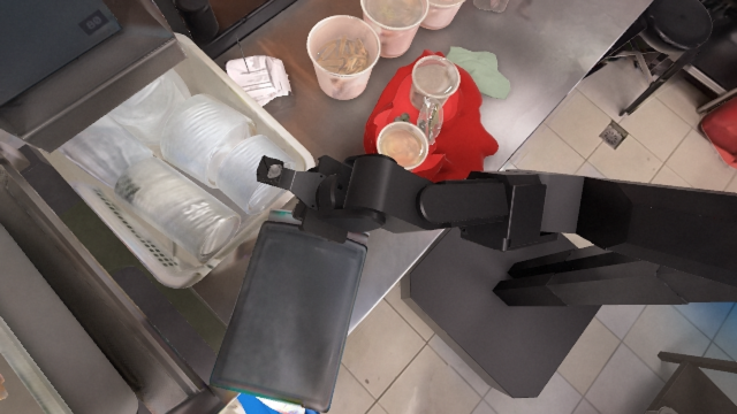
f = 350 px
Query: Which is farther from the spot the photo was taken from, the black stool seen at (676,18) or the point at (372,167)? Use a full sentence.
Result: Of the black stool seen at (676,18) and the point at (372,167), the one sitting further away is the black stool seen at (676,18).
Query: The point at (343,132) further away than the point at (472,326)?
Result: No
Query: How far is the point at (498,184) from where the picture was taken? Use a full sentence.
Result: The estimated depth of the point at (498,184) from the camera is 17.8 inches.
